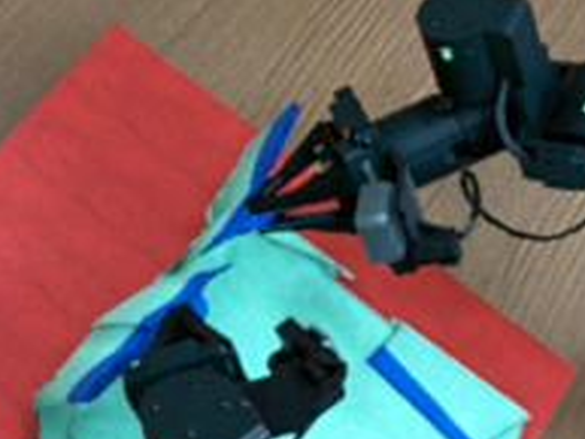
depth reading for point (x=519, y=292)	1.42 m
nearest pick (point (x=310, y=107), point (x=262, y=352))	point (x=262, y=352)
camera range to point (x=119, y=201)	1.23 m
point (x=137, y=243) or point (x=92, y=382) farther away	point (x=137, y=243)
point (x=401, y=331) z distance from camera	1.25 m
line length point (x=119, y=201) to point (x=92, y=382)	0.25 m
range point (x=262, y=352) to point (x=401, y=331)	0.12 m
